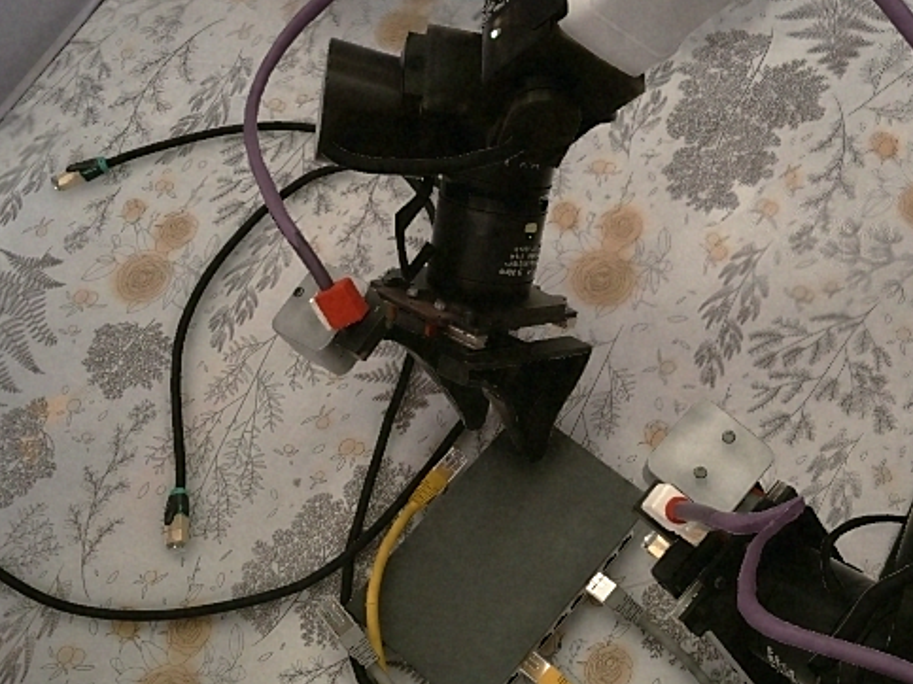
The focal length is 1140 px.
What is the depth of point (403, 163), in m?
0.523
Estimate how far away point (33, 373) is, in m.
0.749
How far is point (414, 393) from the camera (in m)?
0.720
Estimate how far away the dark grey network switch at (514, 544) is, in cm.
64.1
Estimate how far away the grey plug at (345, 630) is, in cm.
62.7
